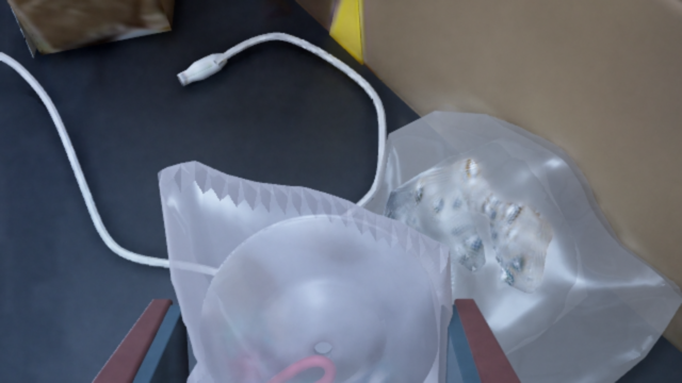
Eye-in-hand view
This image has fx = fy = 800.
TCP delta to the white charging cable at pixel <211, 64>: 7.3 cm to the left, then 1.9 cm up, then 32.9 cm forward
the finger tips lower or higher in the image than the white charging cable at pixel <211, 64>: lower
